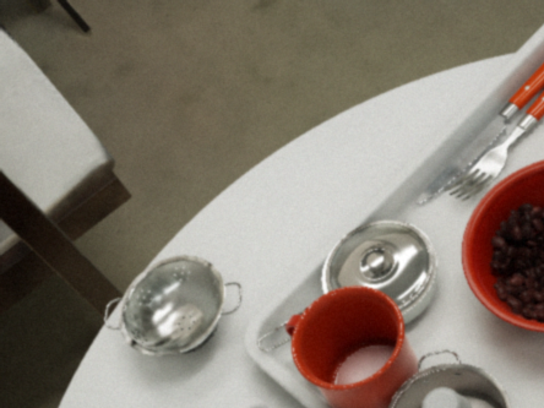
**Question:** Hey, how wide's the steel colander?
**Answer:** I'd say 10.0 cm.

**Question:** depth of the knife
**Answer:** 107.4 cm or so.

